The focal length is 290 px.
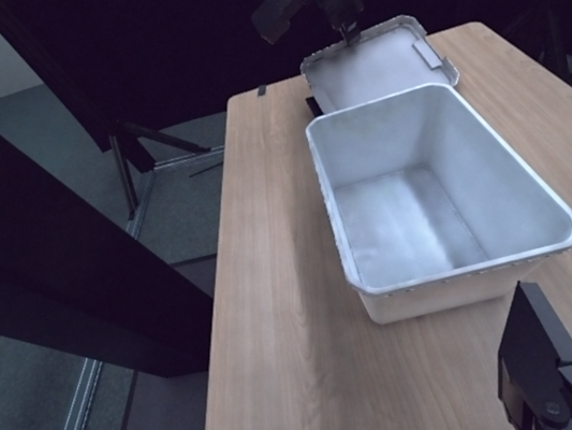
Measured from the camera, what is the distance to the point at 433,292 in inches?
9.62

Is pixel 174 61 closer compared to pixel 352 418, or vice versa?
pixel 352 418

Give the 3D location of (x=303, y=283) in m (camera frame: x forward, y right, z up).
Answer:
(0.374, 0.023, -0.088)

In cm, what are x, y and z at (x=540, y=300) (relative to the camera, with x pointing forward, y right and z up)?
(10.7, 9.8, -3.3)

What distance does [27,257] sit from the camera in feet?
1.14

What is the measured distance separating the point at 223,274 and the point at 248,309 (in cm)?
6.8

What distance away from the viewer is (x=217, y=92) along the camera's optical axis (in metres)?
1.85

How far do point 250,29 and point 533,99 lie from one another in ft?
4.83

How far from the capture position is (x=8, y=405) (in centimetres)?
110.9

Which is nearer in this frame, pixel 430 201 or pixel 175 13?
pixel 430 201

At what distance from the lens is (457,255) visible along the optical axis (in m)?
0.33

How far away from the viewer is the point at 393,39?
1.839ft

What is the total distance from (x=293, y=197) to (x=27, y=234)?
33.6 cm

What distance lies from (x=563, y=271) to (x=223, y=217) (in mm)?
445

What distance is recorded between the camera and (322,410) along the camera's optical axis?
288mm

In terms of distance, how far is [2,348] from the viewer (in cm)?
127.1

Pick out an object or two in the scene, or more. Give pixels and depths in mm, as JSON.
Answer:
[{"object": "white storage box", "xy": [483, 215], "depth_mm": 310}]

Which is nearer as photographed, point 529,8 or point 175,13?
point 529,8
